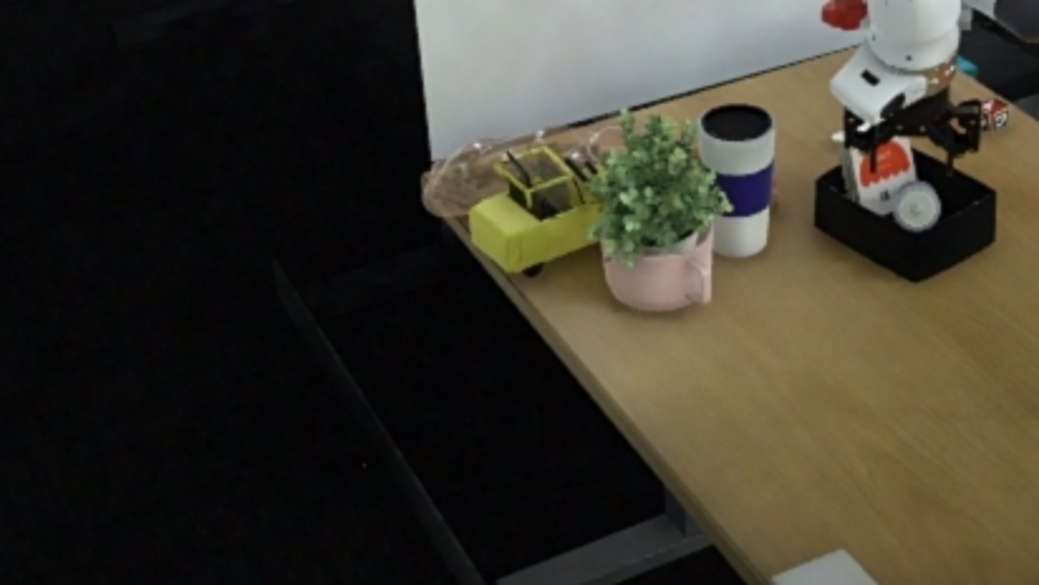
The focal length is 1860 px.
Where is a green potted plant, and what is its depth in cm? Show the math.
Location: (641, 220)
Endpoints: (622, 133), (674, 254)
Span in the image = sqrt((674 - 622)^2 + (254 - 133)^2) = 132 px
True span: about 14.3 cm
Distance from the camera = focal length * true span / span in the image = 1860 * 14.3 / 132 = 201.5 cm
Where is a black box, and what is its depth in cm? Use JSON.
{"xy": [967, 197], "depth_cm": 215.4}
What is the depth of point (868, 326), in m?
2.019
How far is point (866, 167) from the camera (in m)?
2.168
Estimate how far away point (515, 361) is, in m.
3.185
